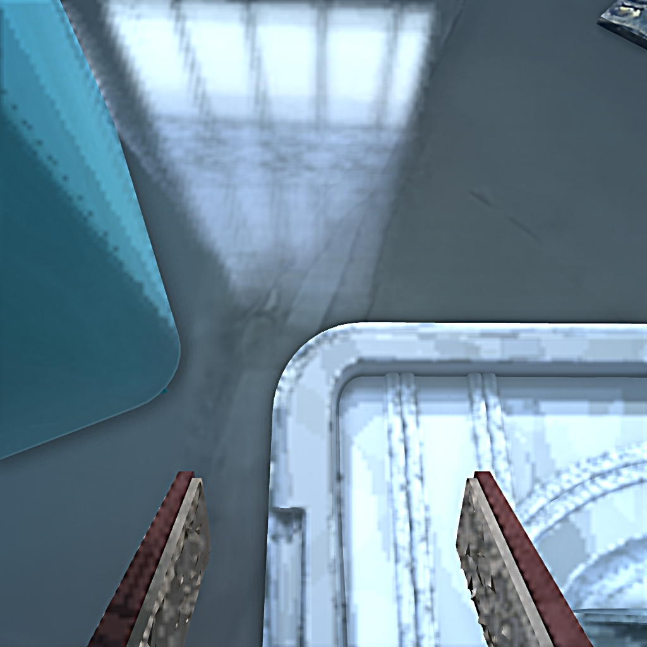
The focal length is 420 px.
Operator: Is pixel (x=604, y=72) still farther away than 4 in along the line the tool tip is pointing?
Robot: yep
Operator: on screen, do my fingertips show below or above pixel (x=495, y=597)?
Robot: above
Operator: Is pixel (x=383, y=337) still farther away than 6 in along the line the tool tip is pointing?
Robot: nope
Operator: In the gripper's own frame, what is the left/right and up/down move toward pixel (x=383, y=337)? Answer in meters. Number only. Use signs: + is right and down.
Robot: (0.021, -0.011)
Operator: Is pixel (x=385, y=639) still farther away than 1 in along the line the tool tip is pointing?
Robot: nope
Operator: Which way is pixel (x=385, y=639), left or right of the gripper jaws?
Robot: right
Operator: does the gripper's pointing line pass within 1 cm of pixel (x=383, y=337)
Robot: nope
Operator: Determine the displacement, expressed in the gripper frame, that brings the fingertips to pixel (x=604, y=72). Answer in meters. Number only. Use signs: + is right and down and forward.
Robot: (0.161, -0.118, 0.209)
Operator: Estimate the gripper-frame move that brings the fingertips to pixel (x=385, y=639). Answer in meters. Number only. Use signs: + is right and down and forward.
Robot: (0.018, 0.068, 0.011)
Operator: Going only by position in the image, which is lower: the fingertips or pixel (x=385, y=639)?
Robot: pixel (x=385, y=639)
